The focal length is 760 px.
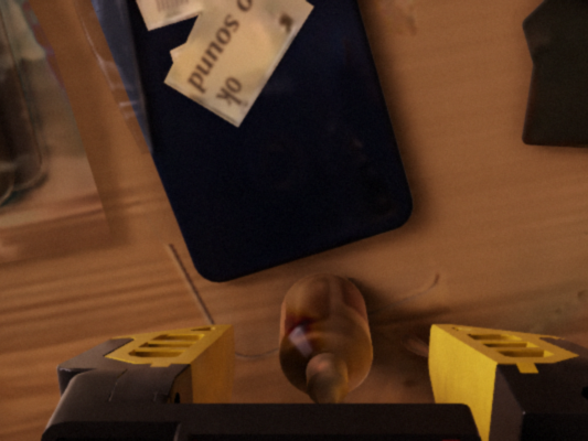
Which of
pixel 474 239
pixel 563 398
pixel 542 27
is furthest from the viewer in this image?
pixel 474 239

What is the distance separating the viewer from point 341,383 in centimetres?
19.6

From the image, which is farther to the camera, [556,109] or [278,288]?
[278,288]

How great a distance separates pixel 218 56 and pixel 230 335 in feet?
0.250

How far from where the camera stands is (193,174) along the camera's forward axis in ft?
0.724

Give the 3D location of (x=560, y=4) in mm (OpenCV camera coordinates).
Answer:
(73, -59, 205)

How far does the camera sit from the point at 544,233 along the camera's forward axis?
0.756ft

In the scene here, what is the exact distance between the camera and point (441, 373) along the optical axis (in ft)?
0.641

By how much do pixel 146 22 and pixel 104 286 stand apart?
3.25 inches

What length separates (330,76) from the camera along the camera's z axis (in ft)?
0.692

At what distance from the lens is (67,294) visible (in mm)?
239

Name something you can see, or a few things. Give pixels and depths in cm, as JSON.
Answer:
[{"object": "small dropper bottle", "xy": [343, 333], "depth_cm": 20.6}]

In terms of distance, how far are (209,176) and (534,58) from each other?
0.098m

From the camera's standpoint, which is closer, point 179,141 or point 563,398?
point 563,398

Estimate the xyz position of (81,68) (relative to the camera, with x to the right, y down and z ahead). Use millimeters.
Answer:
(-60, -43, 216)

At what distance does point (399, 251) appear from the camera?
0.764 ft

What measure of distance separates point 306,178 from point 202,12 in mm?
54

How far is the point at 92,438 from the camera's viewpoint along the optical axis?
12.6cm
